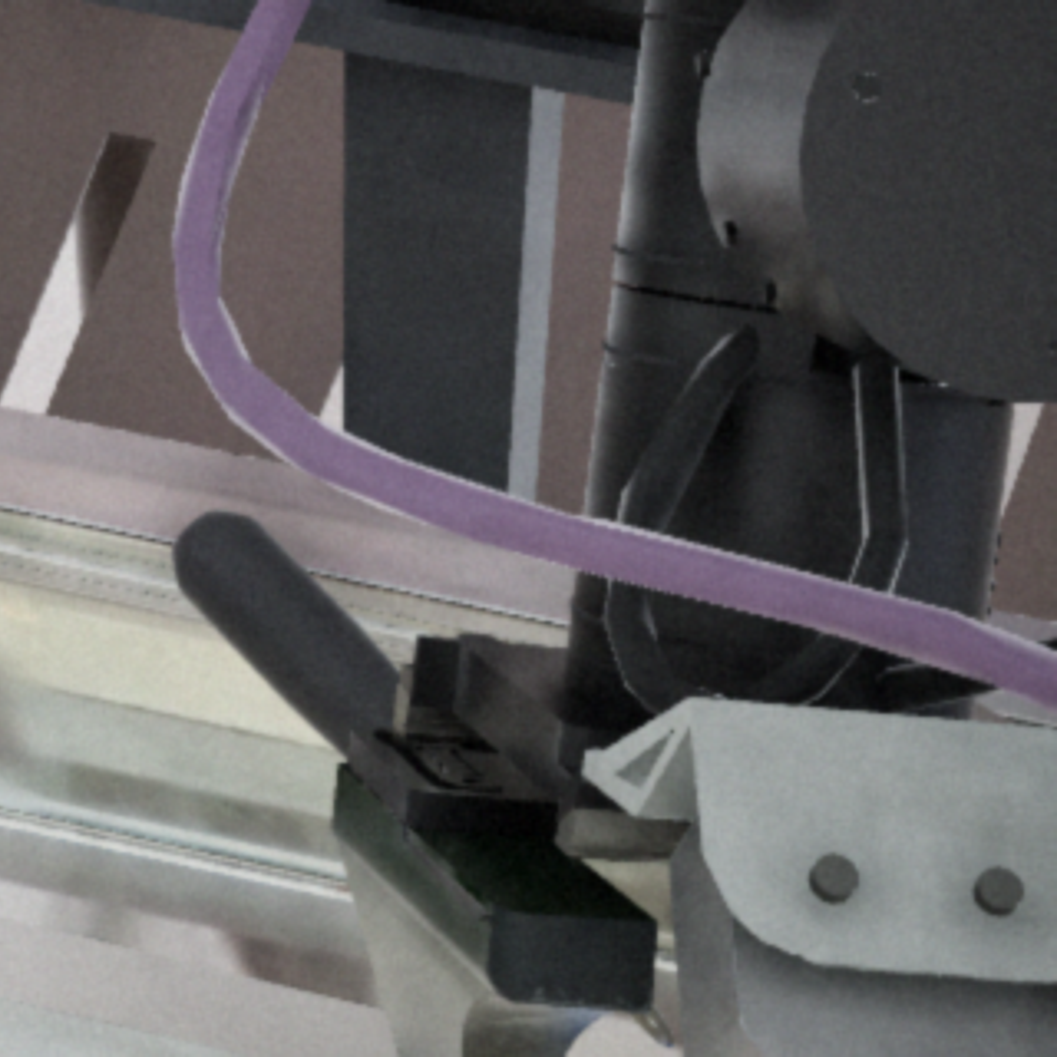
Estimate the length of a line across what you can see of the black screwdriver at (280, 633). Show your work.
True size ≈ 2.0 cm
Edges: (250, 663), (326, 591)
Size in pixels = √((326 - 250)² + (663 - 591)²) = 105 px
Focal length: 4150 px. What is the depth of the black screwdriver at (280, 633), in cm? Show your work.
Depth = focal length × true size / size in pixels = 4150 × 2.0 / 105 = 79.0 cm
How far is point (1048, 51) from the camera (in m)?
0.47
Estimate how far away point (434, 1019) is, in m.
0.58
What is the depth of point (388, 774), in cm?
59.0
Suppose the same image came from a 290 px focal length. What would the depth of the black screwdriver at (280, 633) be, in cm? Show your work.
Depth = focal length × true size / size in pixels = 290 × 2.0 / 105 = 5.5 cm
